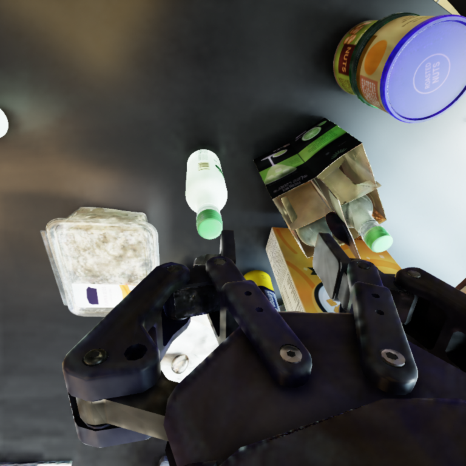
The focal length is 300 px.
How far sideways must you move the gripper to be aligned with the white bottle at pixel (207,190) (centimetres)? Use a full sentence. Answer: The side offset from the fingertips to the white bottle at pixel (207,190) works out to 4.9 cm left.
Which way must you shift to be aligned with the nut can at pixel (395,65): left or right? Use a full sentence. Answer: The nut can at pixel (395,65) lies to the gripper's right.
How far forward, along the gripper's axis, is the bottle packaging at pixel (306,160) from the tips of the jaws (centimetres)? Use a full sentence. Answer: Counting only the direction the gripper points, the bottle packaging at pixel (306,160) is ahead of the jaw tips by 20.7 cm.
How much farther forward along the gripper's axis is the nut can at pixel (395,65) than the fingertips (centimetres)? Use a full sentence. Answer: The remaining forward travel before the fingers are even with the nut can at pixel (395,65) is 13.7 cm.
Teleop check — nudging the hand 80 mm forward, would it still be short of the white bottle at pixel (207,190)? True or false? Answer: True
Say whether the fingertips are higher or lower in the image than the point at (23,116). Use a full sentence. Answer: In the image, the fingertips appear lower than the point at (23,116).
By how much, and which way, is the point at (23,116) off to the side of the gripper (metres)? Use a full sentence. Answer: With respect to the gripper tips, the lateral displacement of the point at (23,116) is 0.275 m left.
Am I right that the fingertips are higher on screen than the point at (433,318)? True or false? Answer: True.
